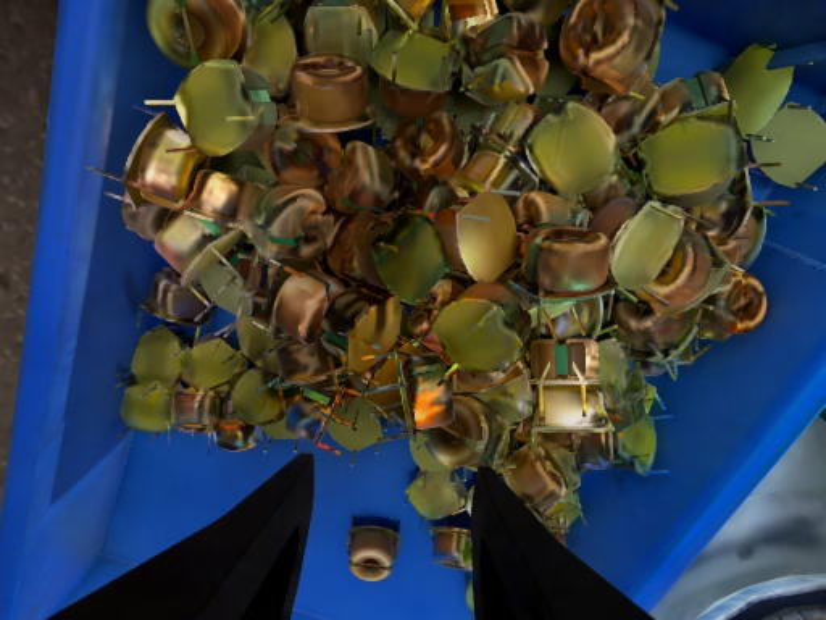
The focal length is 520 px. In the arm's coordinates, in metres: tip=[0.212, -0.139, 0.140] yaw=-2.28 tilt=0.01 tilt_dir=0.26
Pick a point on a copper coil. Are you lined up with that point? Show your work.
Copper coil: pixel (412, 272)
Spot straight below the gripper: (411, 302)
Gap right in the image ≈ 0.000 m
Gap up in the image ≈ 0.022 m
Image right, in the arm's axes = (cos(yaw), sin(yaw)) = (cos(-2.28), sin(-2.28)) = (-0.651, -0.759)
Image up, in the arm's axes = (-sin(yaw), cos(yaw)) = (0.759, -0.651)
Move = gap right · image right + gap up · image up = 0.000 · (-0.651, -0.759) + 0.022 · (0.759, -0.651) = (0.017, -0.014) m
Target = tip + move = (0.212, -0.139) + (0.017, -0.014) = (0.229, -0.153) m
Distance to move = √(0.017² + (-0.014)²) = 0.022 m
Lined up (within 0.02 m)? 0.022 ≥ 0.02, so no
